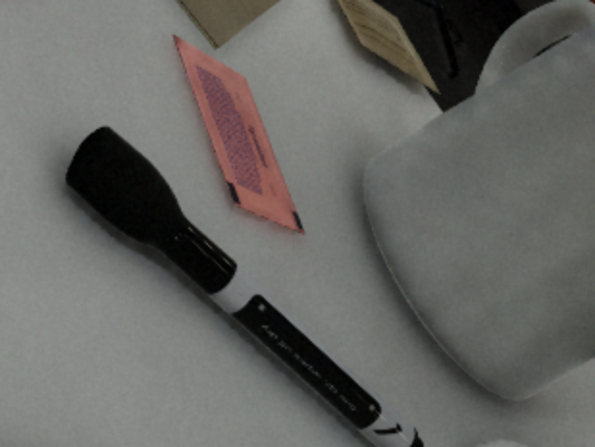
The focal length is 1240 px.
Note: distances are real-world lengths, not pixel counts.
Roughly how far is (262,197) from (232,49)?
7.1cm

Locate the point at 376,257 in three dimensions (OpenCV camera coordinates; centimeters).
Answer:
(2.5, 1.1, 40.5)

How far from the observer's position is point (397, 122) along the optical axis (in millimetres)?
504

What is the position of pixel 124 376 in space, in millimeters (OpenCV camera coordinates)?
(-36, 32, 257)

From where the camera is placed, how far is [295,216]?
36.6 centimetres

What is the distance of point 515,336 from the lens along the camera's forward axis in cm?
39.4

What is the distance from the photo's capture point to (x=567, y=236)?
37.8cm

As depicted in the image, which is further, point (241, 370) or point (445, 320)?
point (445, 320)

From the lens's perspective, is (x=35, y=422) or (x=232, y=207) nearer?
(x=35, y=422)

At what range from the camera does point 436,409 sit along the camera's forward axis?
0.376m

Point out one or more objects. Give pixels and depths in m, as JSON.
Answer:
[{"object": "marker", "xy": [322, 376], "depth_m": 0.311}, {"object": "white mug", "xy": [463, 220], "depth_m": 0.389}]

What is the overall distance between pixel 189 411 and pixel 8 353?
0.051 m

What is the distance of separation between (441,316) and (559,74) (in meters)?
0.084

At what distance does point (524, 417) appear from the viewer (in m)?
0.432

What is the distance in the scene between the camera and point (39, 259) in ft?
0.839

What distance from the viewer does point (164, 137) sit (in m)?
0.331

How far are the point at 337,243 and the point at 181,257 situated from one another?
104mm

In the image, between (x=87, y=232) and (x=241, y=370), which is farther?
(x=241, y=370)
